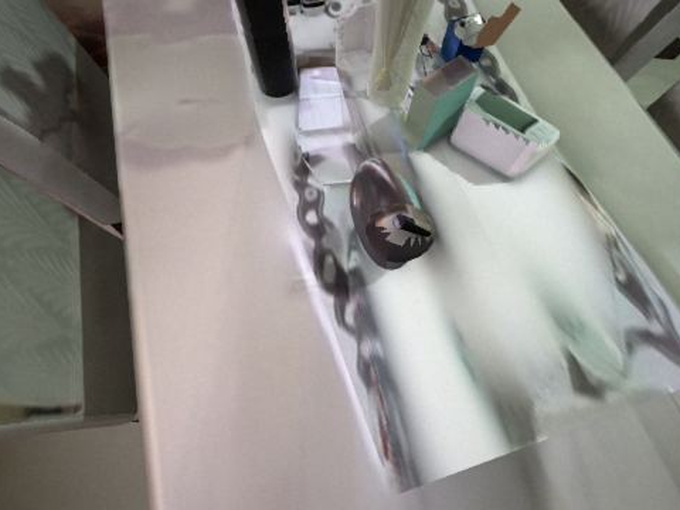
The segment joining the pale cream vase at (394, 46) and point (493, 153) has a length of 8.6 inches.
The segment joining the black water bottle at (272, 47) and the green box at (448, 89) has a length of 10.6 inches.
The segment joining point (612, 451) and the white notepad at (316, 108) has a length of 24.8 inches.
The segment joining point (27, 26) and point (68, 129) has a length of 8.4 inches.
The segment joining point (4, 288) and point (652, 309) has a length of 35.8 inches.
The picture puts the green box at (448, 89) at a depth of 21.6 inches.
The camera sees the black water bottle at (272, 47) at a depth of 23.1 inches.
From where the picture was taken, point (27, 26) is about 29.1 inches away.
